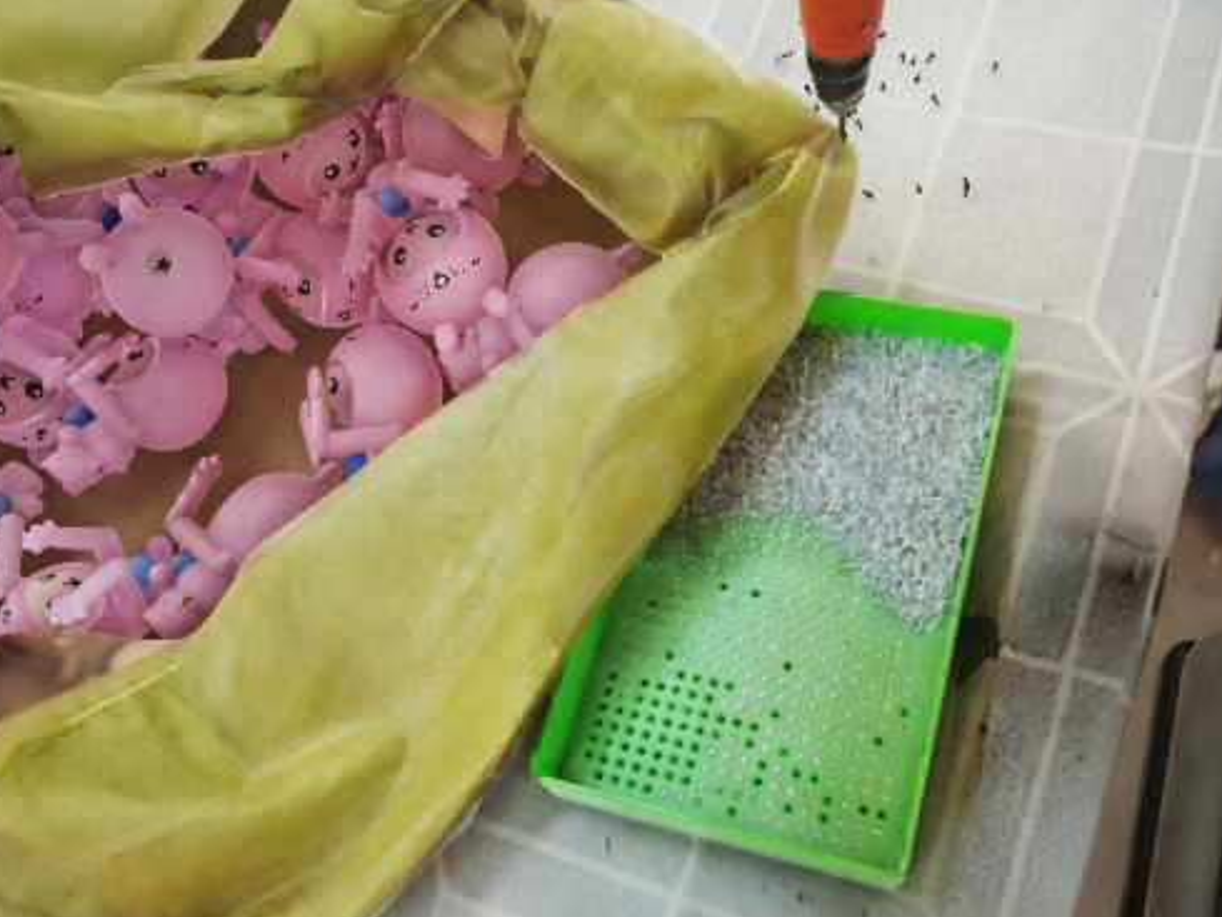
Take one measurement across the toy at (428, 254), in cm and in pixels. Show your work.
Physical size ≈ 5.8 cm
Edges: (384, 307), (468, 207)
Size in the image = √((468 - 384)² + (307 - 207)²) = 131 px
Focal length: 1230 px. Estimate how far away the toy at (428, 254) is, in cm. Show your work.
Distance = focal length × physical size / size in the image = 1230 × 5.8 / 131 = 54.5 cm
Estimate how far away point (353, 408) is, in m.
0.55
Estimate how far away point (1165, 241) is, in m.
0.58
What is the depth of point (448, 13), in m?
0.47
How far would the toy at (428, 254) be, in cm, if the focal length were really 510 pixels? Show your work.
Distance = focal length × physical size / size in the image = 510 × 5.8 / 131 = 22.6 cm
